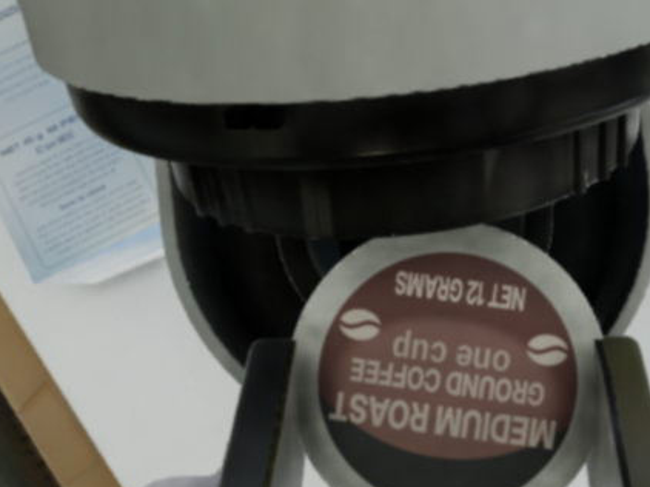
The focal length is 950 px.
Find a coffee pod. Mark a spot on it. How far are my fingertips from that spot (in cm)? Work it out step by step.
Where the fingertips would meet: at (446, 373), depth ≈ 15.6 cm
Coffee pod: at (459, 350), depth ≈ 14.5 cm
Forward = object depth - fingertip depth = 14.5 - 15.6 = -1.1 cm
Right of the fingertips ≈ 0.2 cm
Down from the fingertips ≈ -0.5 cm
Total distance = √(forward² + right² + down²) = √((-1.1)² + 0.2² + (-0.5)²) = 1.2 cm
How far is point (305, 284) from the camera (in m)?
0.21
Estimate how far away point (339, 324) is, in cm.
14.6
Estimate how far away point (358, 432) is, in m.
0.15
